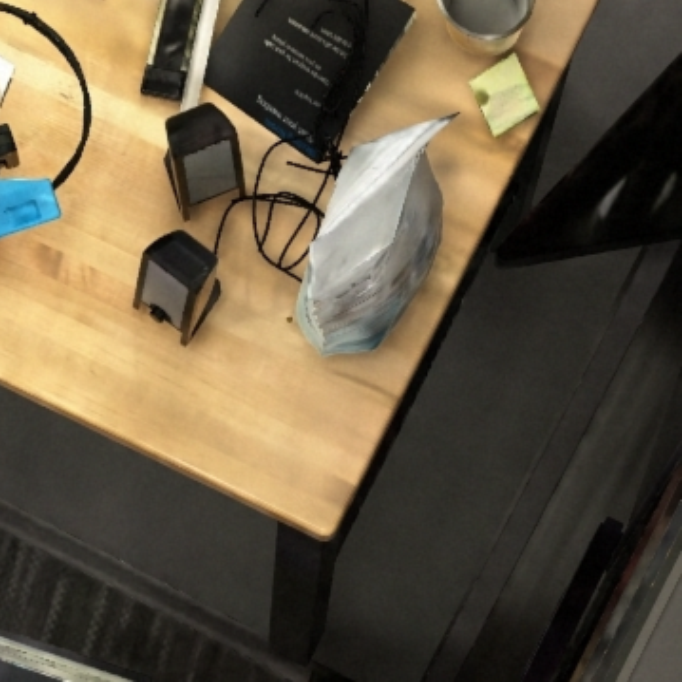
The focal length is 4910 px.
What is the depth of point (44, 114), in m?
4.644
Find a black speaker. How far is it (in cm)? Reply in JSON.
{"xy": [208, 168], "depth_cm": 451.2}
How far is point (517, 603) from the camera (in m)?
5.565
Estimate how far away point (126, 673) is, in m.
4.622
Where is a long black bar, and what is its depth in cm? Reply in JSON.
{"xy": [168, 37], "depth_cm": 464.1}
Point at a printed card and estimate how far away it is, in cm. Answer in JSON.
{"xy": [287, 90], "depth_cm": 463.0}
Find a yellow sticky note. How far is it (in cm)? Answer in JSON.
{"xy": [502, 107], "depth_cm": 462.4}
